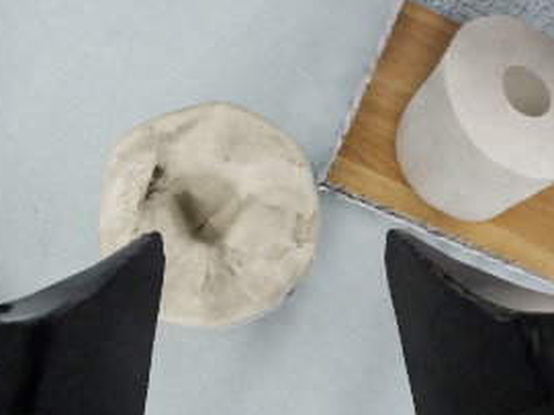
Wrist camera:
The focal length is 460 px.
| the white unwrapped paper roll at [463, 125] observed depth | 0.234 metres |
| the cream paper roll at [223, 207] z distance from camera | 0.240 metres |
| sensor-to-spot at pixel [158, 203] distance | 0.211 metres |
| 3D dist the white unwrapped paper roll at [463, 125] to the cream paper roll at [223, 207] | 0.136 metres |
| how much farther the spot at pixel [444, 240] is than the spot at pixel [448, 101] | 0.092 metres |
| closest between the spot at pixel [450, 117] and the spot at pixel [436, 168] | the spot at pixel [450, 117] |
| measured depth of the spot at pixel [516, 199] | 0.269 metres |
